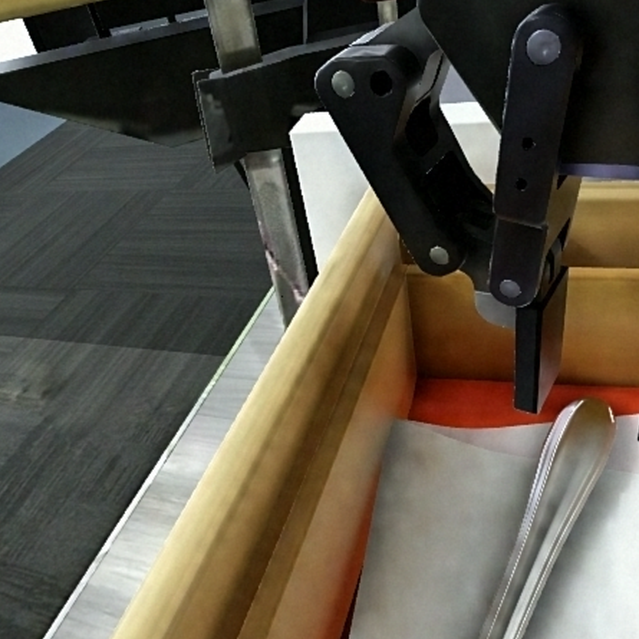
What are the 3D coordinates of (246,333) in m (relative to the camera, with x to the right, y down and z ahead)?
(-0.176, 0.038, 1.550)

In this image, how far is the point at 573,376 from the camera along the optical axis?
0.245 metres

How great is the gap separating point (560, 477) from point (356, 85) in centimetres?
13.4

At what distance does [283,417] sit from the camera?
17.0cm

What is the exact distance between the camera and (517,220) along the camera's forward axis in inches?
5.80

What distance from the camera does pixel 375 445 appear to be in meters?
0.214

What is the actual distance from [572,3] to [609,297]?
0.121m

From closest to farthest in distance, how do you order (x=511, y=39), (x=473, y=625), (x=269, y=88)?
(x=511, y=39) → (x=473, y=625) → (x=269, y=88)

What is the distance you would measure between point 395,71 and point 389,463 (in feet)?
0.417

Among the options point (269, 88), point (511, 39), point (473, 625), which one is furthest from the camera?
point (269, 88)

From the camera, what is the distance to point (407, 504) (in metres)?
0.210

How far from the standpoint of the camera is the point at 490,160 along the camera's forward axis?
0.798 ft

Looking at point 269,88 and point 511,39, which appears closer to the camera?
point 511,39

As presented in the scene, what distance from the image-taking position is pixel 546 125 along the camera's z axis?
0.131m

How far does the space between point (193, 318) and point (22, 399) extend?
0.449m

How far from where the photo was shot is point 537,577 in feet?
0.597

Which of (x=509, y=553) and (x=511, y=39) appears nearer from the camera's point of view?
(x=511, y=39)

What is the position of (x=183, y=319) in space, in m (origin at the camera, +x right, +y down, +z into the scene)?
(-0.348, 0.004, 1.651)

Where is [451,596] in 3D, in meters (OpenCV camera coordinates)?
(0.039, 0.083, 0.189)

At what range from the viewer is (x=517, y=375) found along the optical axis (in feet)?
0.592

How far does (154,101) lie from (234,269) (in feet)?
4.740

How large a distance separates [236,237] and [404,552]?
1.797m
